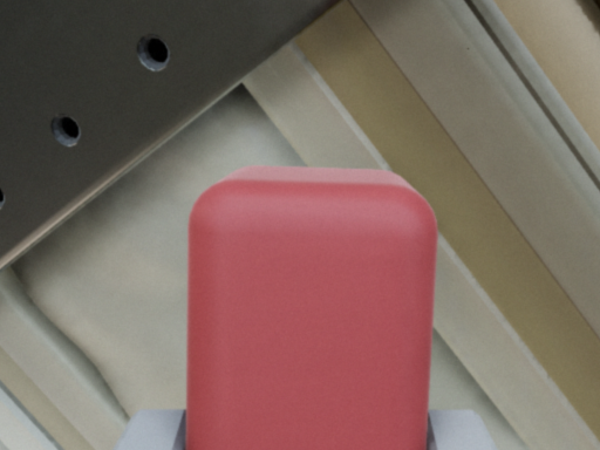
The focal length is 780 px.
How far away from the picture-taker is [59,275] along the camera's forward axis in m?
0.19

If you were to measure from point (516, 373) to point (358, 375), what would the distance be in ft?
0.28

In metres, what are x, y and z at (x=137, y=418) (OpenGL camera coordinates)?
(-0.018, -0.022, -0.087)

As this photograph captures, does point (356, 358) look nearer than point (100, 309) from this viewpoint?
Yes

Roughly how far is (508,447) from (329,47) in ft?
0.30

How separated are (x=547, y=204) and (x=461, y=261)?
2.0 centimetres

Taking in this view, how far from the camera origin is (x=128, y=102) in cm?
14.1

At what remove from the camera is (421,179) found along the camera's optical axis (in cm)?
14.3

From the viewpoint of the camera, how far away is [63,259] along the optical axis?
0.604ft

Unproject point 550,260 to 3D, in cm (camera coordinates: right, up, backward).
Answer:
(4.6, -0.7, -14.1)

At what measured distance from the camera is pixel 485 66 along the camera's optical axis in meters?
0.13

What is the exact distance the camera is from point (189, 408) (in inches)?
3.22

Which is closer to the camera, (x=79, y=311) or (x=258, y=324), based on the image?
(x=258, y=324)

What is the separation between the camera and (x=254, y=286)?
7.7cm

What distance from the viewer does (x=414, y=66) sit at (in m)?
0.14

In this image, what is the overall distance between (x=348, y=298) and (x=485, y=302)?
7.9 centimetres

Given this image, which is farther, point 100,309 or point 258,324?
point 100,309
